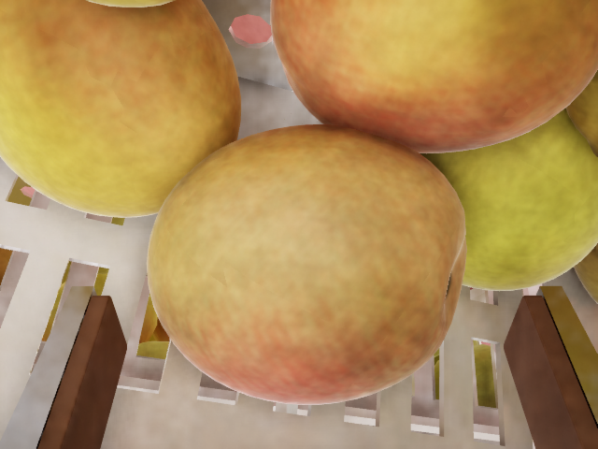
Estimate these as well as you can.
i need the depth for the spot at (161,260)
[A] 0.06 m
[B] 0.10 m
[B] 0.10 m
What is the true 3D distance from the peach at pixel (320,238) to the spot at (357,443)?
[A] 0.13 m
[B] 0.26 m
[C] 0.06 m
[C] 0.06 m
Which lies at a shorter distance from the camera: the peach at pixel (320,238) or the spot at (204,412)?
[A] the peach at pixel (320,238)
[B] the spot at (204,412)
[A] the peach at pixel (320,238)
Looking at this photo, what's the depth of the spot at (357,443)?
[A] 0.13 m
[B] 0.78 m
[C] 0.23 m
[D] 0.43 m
[A] 0.13 m
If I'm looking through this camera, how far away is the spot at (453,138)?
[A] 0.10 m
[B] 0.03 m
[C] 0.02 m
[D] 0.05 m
[A] 0.10 m
